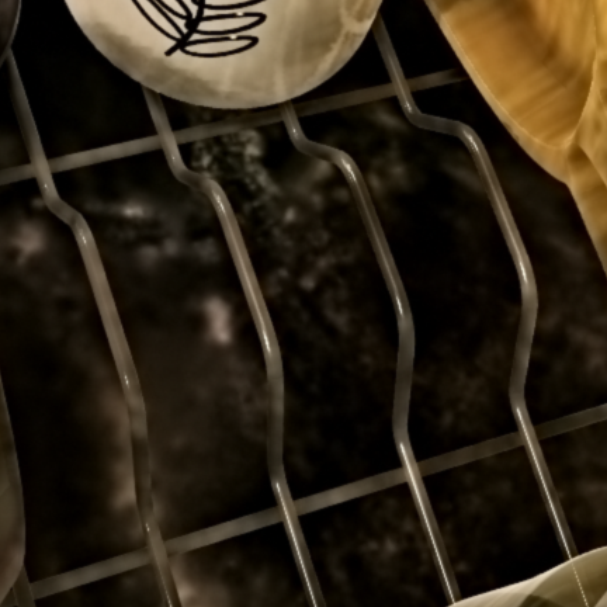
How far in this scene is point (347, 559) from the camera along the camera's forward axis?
419 mm

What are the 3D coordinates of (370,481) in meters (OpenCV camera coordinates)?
(0.015, 0.041, 0.371)

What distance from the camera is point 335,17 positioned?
35.2cm

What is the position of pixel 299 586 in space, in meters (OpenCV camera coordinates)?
(-0.001, 0.072, 0.415)

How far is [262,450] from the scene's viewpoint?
423 millimetres

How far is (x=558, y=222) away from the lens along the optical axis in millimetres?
458

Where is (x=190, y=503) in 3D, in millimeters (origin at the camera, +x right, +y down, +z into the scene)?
(-29, 51, 415)

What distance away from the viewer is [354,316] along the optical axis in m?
0.438

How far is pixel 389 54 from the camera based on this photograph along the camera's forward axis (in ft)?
1.313

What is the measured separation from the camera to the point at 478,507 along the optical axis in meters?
0.430

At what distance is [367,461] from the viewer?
42.7 cm

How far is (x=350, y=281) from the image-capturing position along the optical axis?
0.440 m
